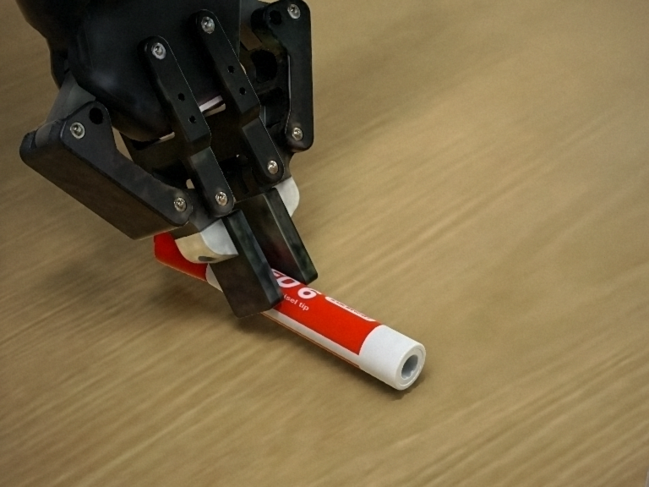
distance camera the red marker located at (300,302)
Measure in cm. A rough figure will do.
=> about 89 centimeters
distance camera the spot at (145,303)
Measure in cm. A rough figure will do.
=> about 92 centimeters
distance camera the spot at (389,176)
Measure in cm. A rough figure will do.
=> about 100 centimeters
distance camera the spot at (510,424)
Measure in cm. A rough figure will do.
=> about 87 centimeters
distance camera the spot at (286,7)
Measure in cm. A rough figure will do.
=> about 92 centimeters
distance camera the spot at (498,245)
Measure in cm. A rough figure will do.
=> about 96 centimeters
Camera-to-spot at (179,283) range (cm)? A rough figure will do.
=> about 93 centimeters
